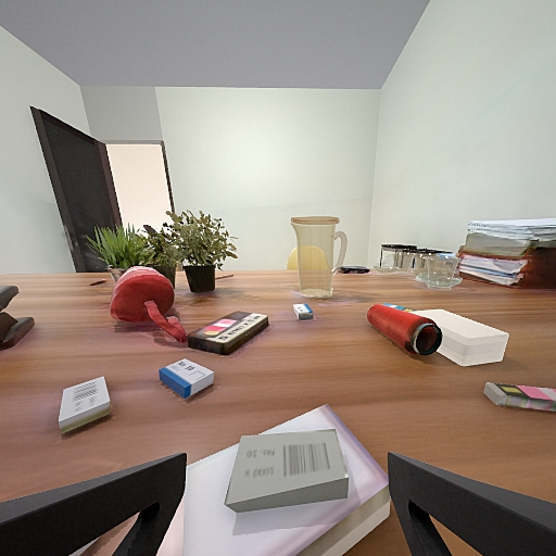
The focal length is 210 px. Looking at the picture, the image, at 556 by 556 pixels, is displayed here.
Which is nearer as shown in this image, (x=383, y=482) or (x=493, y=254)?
(x=383, y=482)

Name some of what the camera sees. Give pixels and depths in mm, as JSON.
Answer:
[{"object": "pitcher", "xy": [313, 283], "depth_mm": 515}, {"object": "white box", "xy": [456, 341], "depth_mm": 212}, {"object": "red cylinder", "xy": [411, 338], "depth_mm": 229}, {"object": "reddish-brown file holder", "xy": [532, 270], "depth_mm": 524}, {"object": "potted artificial plant", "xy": [197, 273], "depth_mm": 613}]

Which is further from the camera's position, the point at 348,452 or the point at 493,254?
the point at 493,254

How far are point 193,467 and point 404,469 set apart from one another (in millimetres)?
112

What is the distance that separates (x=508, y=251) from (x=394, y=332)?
26.39 inches

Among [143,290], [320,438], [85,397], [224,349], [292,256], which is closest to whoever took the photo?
[320,438]

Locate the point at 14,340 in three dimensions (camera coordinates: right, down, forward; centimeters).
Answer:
(-37.3, 10.3, 33.8)

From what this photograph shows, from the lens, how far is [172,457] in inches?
2.61

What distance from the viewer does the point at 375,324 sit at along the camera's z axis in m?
0.308

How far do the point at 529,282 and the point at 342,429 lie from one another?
0.831 metres

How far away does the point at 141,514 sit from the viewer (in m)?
0.058

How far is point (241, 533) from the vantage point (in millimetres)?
77

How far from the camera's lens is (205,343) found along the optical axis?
27.9cm

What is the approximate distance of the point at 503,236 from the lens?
583 millimetres

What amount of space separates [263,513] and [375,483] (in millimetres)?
56

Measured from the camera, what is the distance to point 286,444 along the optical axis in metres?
0.102

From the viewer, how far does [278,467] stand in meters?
0.091

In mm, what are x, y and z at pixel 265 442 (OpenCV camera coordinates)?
(-5, 95, 106)
